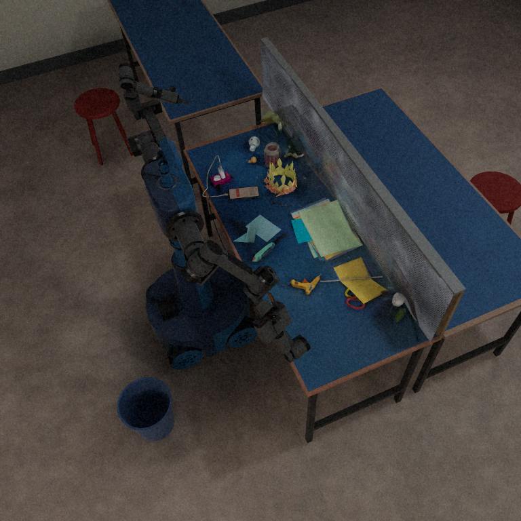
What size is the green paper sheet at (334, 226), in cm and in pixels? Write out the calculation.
Actual size: about 21.5 cm
Edge pixels: (311, 238), (348, 219)
Size in pixels = sqrt((348 - 311)^2 + (238 - 219)^2) = 42 px
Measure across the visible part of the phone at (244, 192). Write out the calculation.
Actual size: about 16.3 cm
Edge pixels: (228, 194), (259, 191)
Size in pixels = sqrt((259 - 228)^2 + (194 - 191)^2) = 31 px
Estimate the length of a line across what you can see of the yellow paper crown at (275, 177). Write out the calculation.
Actual size: about 17.4 cm
Edge pixels: (263, 180), (295, 173)
Size in pixels = sqrt((295 - 263)^2 + (180 - 173)^2) = 33 px
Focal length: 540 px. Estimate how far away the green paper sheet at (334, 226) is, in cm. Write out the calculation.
Distance from the camera = focal length * actual size / size in pixels = 540 * 21.5 / 42 = 276.4 cm
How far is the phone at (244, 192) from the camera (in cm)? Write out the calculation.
Distance from the camera = focal length * actual size / size in pixels = 540 * 16.3 / 31 = 283.9 cm
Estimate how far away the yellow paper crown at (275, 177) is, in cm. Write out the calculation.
Distance from the camera = focal length * actual size / size in pixels = 540 * 17.4 / 33 = 284.7 cm
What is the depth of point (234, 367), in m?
3.075
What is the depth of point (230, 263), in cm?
211.6
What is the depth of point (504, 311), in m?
2.365
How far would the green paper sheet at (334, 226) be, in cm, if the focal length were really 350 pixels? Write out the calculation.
Distance from the camera = focal length * actual size / size in pixels = 350 * 21.5 / 42 = 179.2 cm
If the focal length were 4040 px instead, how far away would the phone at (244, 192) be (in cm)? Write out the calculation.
Distance from the camera = focal length * actual size / size in pixels = 4040 * 16.3 / 31 = 2124.3 cm
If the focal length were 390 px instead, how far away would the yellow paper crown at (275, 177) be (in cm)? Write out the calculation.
Distance from the camera = focal length * actual size / size in pixels = 390 * 17.4 / 33 = 205.6 cm
